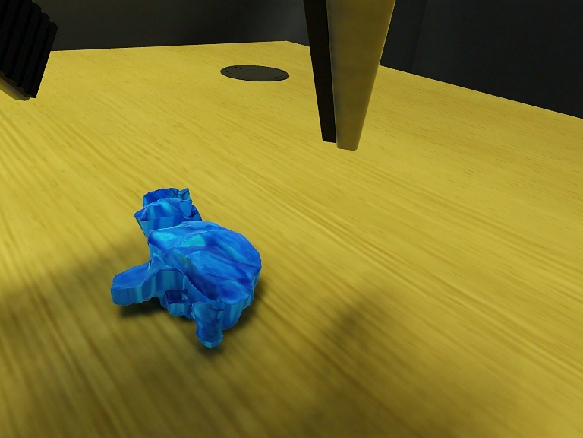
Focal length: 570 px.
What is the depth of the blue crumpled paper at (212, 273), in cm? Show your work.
Physical span ≈ 3.5 cm
Edges: (148, 244), (254, 293)
Span in pixels = √((254 − 148)² + (293 − 244)²) = 117 px
Distance = focal length × physical span ÷ span in pixels = 570 × 3.5 ÷ 117 = 17.1 cm
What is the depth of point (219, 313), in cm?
15.5
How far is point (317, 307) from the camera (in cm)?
17.3
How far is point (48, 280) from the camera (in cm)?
17.9
